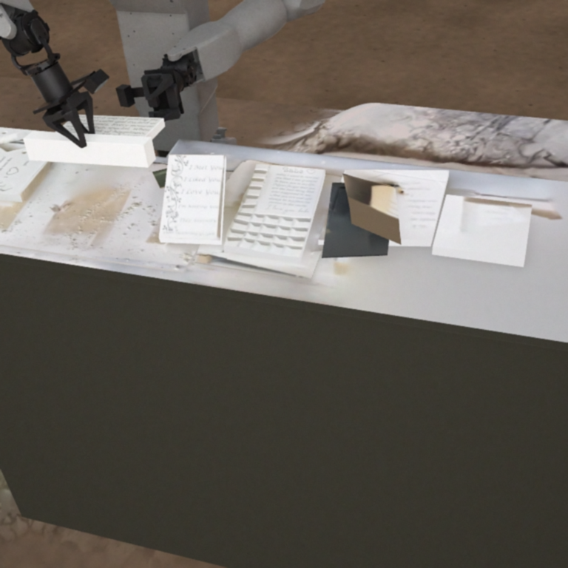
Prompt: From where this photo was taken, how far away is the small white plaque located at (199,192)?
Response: 1.64 metres

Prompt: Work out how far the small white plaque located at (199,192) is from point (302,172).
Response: 0.23 metres

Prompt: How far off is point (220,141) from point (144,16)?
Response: 0.59 metres

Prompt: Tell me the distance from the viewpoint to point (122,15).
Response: 2.04 metres

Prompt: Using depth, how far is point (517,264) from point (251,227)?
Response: 0.50 metres

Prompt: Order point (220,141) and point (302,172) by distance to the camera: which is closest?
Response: Point (302,172)

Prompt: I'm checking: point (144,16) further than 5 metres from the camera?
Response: No

